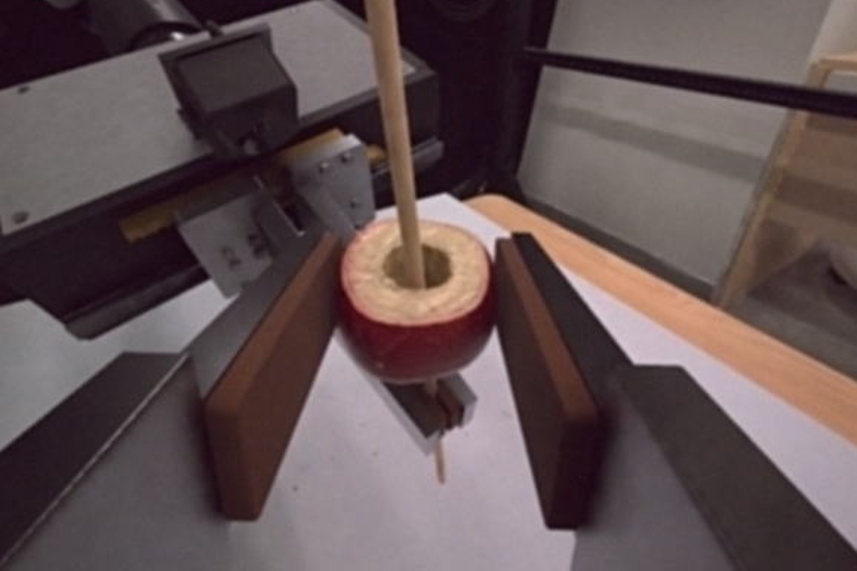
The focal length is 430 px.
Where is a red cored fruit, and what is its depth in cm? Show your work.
Position in the image: (401, 350)
Endpoints: (335, 301), (497, 301)
Apparent size = 497 - 335 = 162 px
True size ≈ 2.7 cm
Depth = focal length * true size / apparent size = 430 * 2.7 / 162 = 7.2 cm
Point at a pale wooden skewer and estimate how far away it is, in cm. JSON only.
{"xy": [381, 25], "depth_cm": 4.0}
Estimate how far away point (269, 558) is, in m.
0.21
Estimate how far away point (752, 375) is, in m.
0.35
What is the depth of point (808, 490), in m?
0.25
